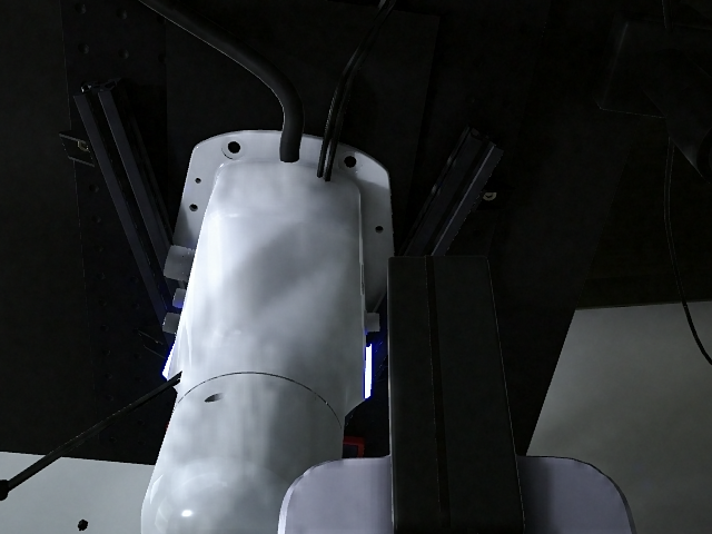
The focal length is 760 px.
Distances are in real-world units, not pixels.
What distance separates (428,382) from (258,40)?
0.44 meters

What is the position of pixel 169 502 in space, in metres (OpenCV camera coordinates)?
(-0.097, 0.122, 0.399)

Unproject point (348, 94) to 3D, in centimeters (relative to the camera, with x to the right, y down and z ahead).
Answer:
(-0.5, -11.4, 50.0)

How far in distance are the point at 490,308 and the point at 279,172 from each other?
43.3 centimetres

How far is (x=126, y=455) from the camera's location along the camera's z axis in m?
0.72

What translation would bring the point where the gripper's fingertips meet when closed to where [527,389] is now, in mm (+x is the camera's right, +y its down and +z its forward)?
(140, 102, 557)

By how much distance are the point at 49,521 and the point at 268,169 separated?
976 mm

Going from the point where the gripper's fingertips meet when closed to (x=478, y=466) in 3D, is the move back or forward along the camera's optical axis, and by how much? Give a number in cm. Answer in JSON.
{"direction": "back", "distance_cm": 3.0}

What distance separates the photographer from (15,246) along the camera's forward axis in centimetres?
59.5

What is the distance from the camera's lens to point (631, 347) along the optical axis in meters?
1.45

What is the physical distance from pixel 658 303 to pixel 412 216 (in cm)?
116.0

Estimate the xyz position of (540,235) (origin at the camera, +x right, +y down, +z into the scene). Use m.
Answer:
(0.141, -0.024, 0.578)

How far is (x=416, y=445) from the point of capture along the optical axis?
7.7 cm

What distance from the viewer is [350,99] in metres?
0.51

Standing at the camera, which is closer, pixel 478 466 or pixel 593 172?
pixel 478 466

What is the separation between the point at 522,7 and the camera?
474 millimetres

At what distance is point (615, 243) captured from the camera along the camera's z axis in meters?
1.59

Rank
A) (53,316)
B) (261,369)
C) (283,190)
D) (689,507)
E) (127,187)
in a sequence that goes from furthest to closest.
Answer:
(689,507) → (53,316) → (127,187) → (283,190) → (261,369)

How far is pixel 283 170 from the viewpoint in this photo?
515 mm

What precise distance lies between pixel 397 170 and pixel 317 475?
46.2 cm

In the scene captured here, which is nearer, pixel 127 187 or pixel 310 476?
pixel 310 476

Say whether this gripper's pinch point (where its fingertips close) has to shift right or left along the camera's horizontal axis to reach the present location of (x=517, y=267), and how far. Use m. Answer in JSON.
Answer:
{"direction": "right", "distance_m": 0.117}

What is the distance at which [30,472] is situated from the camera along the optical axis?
19.02 inches

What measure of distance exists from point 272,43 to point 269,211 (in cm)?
10.7

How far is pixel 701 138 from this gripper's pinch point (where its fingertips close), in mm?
326

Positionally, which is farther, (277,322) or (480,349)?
(277,322)

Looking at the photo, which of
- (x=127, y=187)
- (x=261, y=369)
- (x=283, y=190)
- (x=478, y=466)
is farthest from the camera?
(x=127, y=187)
